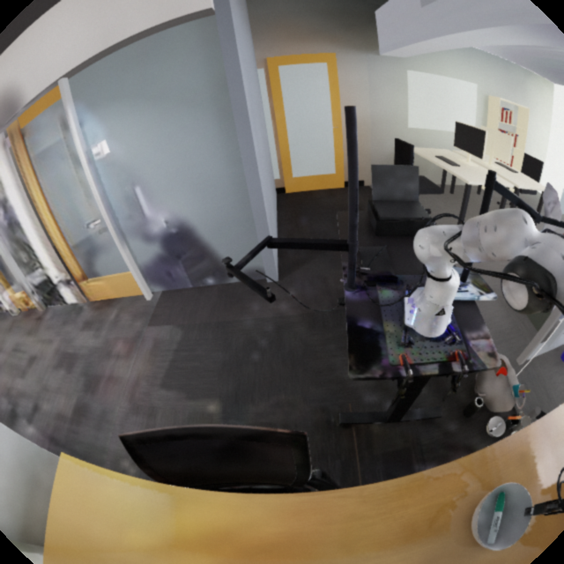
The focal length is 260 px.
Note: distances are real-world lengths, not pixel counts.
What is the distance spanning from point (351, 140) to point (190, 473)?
1.071 meters

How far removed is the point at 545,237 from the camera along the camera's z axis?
0.297 m

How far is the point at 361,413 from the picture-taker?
1.286 metres

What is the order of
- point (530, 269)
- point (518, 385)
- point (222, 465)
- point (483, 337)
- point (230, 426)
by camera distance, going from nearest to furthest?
1. point (530, 269)
2. point (230, 426)
3. point (222, 465)
4. point (483, 337)
5. point (518, 385)

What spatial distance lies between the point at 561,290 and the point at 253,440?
2.162 feet

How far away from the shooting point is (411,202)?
141.9cm

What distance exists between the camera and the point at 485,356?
0.705m

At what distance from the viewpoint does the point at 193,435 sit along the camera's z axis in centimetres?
50.6

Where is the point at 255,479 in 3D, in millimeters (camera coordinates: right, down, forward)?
(-77, 563, 585)

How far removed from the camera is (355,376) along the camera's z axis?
76.8 cm

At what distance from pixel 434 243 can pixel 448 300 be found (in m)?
0.224

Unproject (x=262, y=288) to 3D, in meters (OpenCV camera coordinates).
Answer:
(-0.058, 0.019, 0.761)

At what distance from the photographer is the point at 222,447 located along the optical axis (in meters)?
0.517

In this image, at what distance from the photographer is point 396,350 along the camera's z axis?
80.3cm

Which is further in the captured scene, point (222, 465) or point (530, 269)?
point (222, 465)

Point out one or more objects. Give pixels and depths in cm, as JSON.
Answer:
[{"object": "grey bag", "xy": [493, 391], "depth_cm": 109.7}]

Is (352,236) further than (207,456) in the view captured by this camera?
Yes

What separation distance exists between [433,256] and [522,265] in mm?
303
